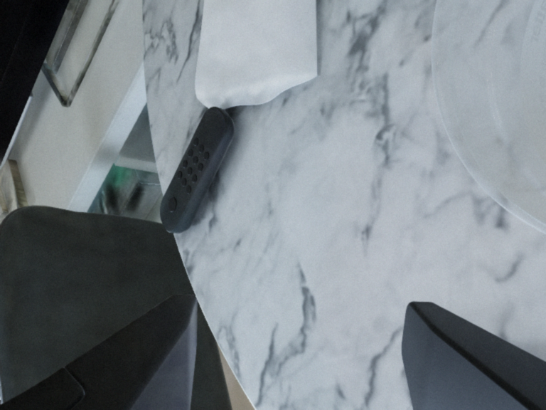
Query: How far apart, point to point, are the surface at (315, 61) and the black remote at (195, 186)? Reply in plain English.
Result: approx 140 millimeters
Query: Check whether the distance from the camera to the black remote at (195, 186) exceeds 1000 millimeters. (yes/no)
Result: No.
Query: From where this photo was taken, how far away is the surface at (441, 184)? Reply in plain English.
Result: I'd say 335 millimeters.
Query: How far into the scene is the surface at (325, 240), counting from the camera? Reply in plain English.
Result: Roughly 398 millimeters from the viewpoint.
Query: Judging from the image, how far is the surface at (441, 184) from the surface at (325, 240)? Reply in plain English.
Result: My estimate is 90 millimeters.
Query: Calculate the distance from the surface at (303, 225) to the surface at (303, 97). Reply in plain English.
Result: About 87 millimeters, straight-line.
Query: Say which is nearer to the lens: the surface at (303, 97) or the surface at (512, 303). Reply in plain English.
Result: The surface at (512, 303), by the look of it.
